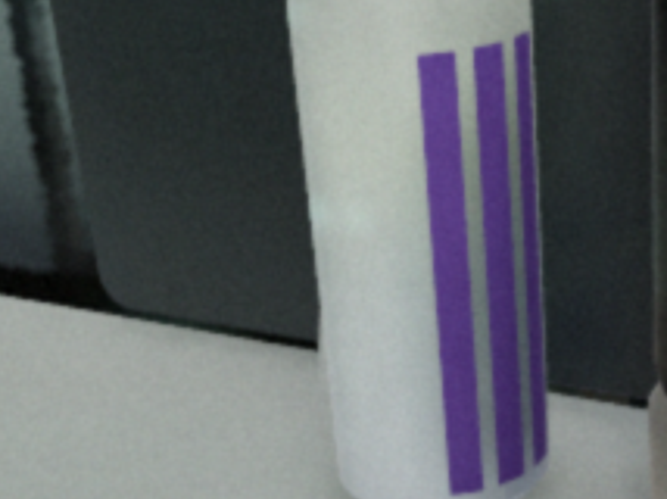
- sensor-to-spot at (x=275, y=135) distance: 54.1 cm
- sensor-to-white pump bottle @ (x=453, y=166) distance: 41.4 cm
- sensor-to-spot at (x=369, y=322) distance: 43.6 cm
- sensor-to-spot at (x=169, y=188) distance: 57.8 cm
